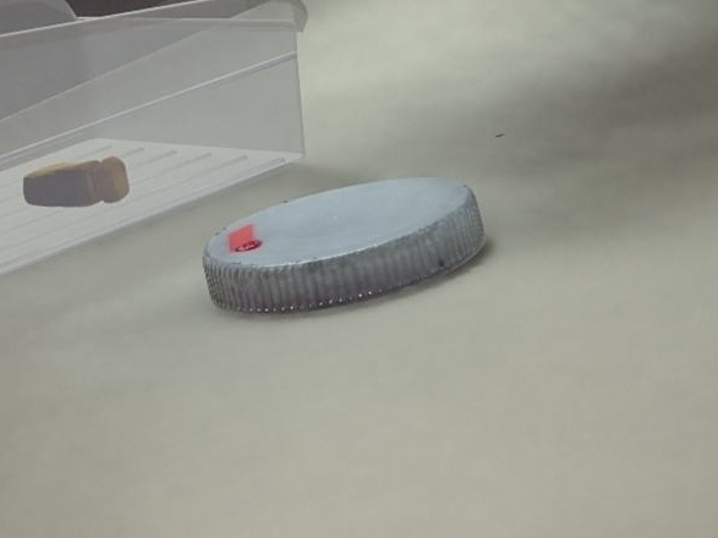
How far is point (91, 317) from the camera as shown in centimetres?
52.3

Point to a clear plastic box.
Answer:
(97,138)

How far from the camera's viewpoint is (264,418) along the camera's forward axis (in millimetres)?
442

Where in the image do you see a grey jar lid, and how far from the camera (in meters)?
[252, 256], 0.504 meters

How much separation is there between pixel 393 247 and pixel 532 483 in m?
0.11

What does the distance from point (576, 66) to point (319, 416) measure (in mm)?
224

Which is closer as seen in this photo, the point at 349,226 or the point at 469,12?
the point at 349,226

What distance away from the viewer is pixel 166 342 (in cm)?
49.5

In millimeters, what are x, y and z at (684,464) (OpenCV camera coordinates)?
(43, 26, 383)

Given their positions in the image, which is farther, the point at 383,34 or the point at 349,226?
the point at 383,34

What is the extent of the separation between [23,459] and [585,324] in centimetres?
9.0

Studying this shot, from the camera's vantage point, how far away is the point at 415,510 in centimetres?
38.8

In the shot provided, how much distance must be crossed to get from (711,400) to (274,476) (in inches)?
2.49

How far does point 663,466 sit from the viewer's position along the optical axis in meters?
0.38

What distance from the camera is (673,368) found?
0.42 metres

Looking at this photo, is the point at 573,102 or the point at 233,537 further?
the point at 573,102

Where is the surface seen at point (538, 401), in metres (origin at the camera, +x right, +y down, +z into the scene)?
(0.026, 0.019, 0.421)

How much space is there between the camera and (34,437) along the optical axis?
1.504ft

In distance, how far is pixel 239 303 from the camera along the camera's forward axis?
503mm
